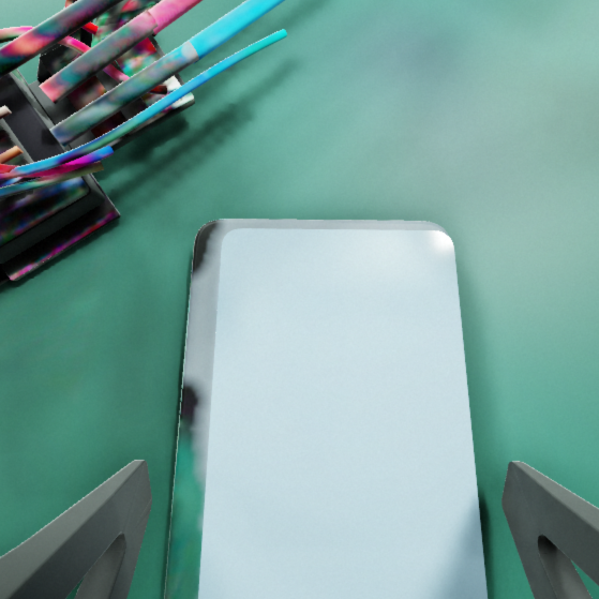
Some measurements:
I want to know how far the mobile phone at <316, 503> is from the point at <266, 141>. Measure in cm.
11
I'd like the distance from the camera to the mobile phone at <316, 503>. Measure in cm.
11
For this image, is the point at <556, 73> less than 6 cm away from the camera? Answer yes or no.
no
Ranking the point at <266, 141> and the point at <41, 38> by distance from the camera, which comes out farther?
point at <266, 141>
